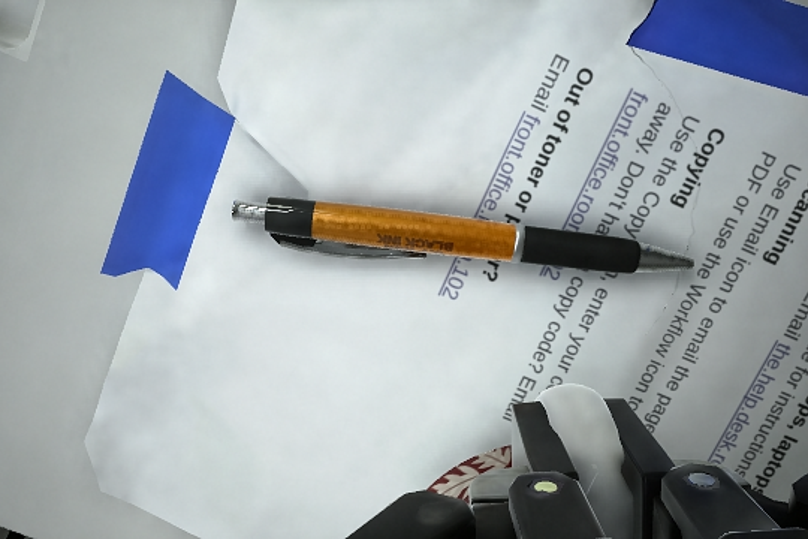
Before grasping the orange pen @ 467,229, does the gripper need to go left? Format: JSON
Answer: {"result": true}
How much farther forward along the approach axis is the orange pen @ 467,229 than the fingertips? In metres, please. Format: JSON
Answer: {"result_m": 0.066}
